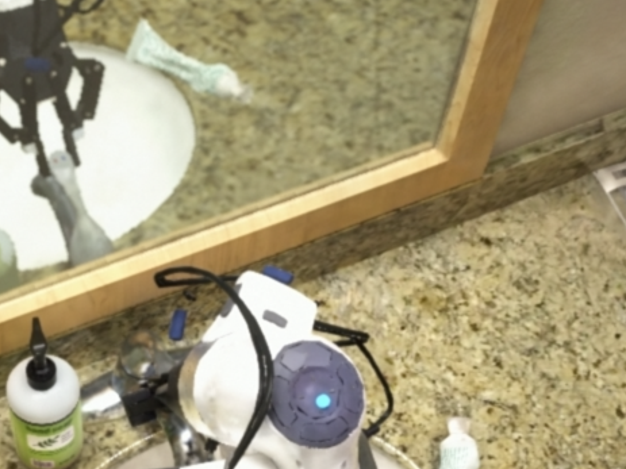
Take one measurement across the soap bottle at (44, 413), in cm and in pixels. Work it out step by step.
Actual size ≈ 6.4 cm
Endpoints: (11, 416), (80, 411)
Size in pixels = √((80 - 11)² + (416 - 411)²) = 69 px
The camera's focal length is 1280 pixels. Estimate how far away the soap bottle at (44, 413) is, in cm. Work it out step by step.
Distance = focal length × actual size / size in pixels = 1280 × 6.4 / 69 = 118.7 cm
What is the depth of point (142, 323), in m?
1.299
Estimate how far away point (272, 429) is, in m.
0.810
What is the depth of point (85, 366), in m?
1.316
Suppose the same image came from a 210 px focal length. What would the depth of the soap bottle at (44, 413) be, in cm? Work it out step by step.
Distance = focal length × actual size / size in pixels = 210 × 6.4 / 69 = 19.5 cm
